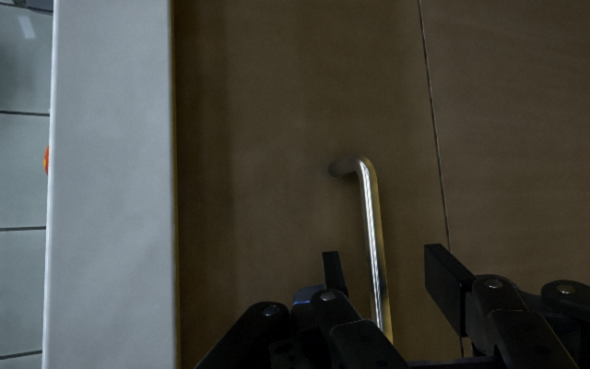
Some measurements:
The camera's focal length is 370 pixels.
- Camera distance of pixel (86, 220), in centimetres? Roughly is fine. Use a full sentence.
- The camera sees pixel (86, 220) at a depth of 12 centimetres.
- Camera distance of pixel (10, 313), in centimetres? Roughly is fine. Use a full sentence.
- The camera sees pixel (10, 313) at a depth of 60 centimetres.
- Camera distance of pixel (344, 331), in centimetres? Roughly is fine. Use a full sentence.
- The camera sees pixel (344, 331) at a depth of 9 centimetres.
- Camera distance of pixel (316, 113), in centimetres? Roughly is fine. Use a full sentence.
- The camera sees pixel (316, 113) at a depth of 20 centimetres.
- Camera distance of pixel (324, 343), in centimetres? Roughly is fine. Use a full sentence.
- The camera sees pixel (324, 343) at a depth of 11 centimetres.
